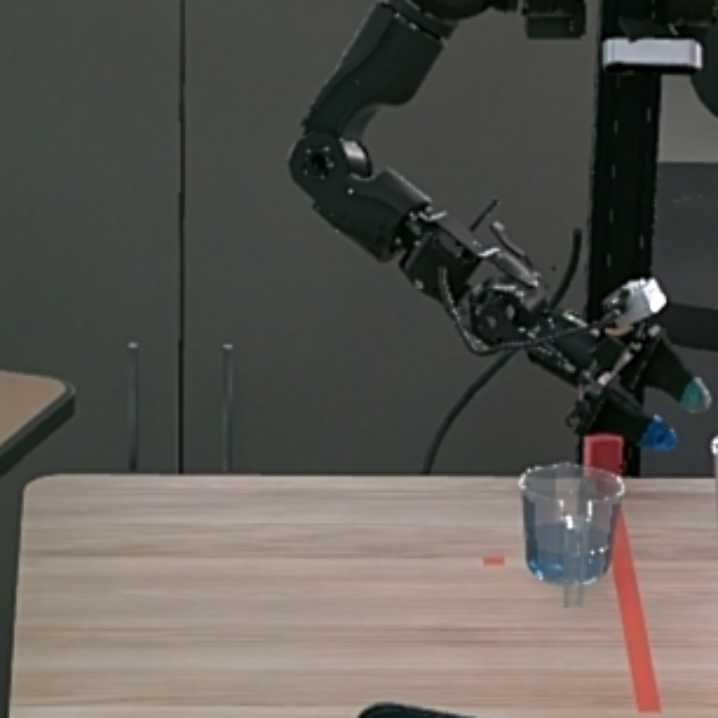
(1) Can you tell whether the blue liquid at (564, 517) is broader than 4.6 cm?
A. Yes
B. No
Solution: A
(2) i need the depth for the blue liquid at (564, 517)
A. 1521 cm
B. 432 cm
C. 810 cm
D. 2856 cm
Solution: B
